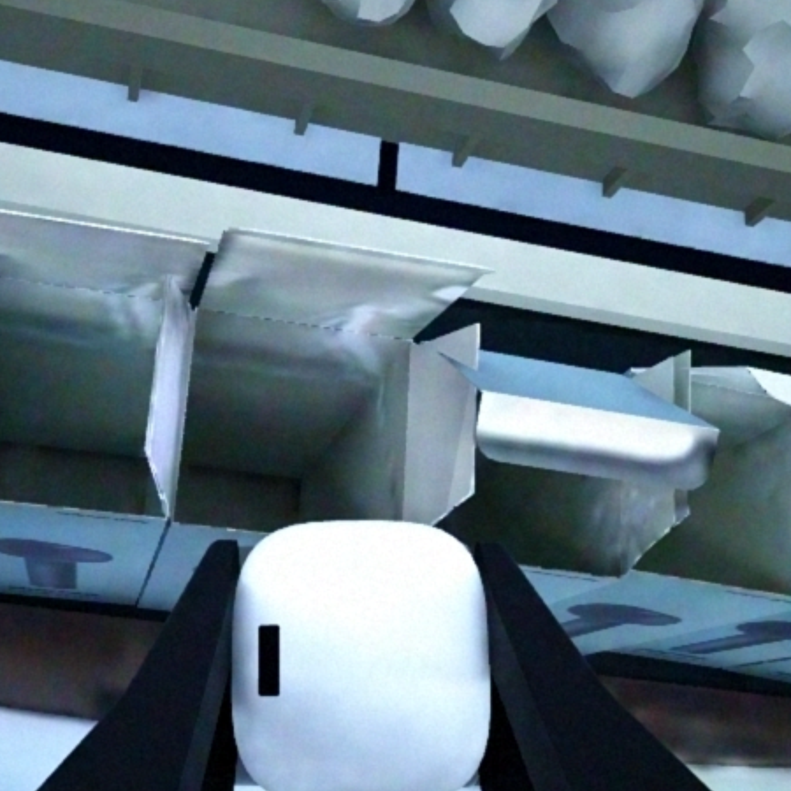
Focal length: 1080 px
the blue carton at <593, 512> forward separation from the fingertips along the gripper's axis: 155mm
the blue carton at <593, 512> sideways correction: 85mm right
